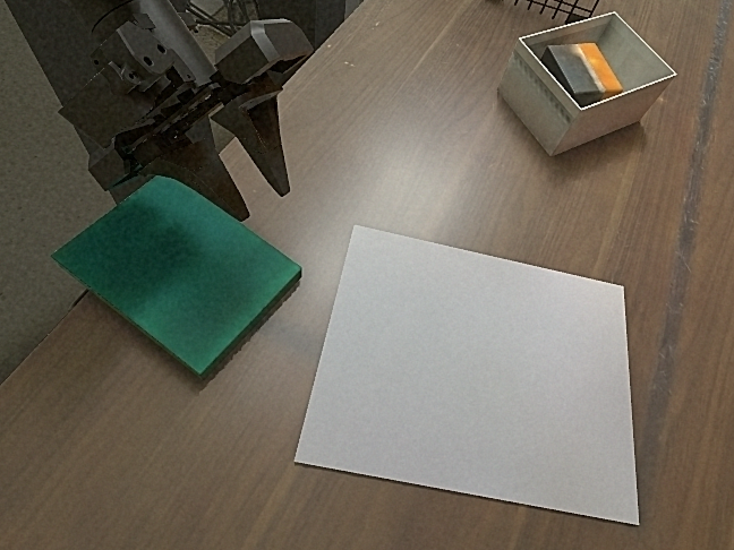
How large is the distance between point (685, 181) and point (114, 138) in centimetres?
59.7

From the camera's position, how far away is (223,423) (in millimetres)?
423

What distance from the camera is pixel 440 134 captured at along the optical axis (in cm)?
57.4

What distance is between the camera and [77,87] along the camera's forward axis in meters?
0.745

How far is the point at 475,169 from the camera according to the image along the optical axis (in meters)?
0.558

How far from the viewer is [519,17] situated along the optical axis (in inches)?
26.89

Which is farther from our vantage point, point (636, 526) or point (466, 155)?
point (466, 155)

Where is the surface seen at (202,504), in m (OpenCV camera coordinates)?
(-0.114, 0.161, 0.399)

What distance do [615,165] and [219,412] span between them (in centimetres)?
49.5

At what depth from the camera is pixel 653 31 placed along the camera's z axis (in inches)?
27.87

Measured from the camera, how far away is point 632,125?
0.617 meters

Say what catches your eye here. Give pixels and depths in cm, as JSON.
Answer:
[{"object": "white rectangular sheet", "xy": [468, 398], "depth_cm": 44.6}]

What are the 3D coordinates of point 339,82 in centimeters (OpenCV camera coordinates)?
(-2.9, -22.3, 59.1)

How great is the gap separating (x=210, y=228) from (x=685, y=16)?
77.1cm

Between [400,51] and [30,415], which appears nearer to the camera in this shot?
[30,415]

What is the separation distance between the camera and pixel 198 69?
1.186ft

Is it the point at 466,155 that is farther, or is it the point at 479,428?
the point at 466,155

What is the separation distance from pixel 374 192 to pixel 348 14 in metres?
1.437
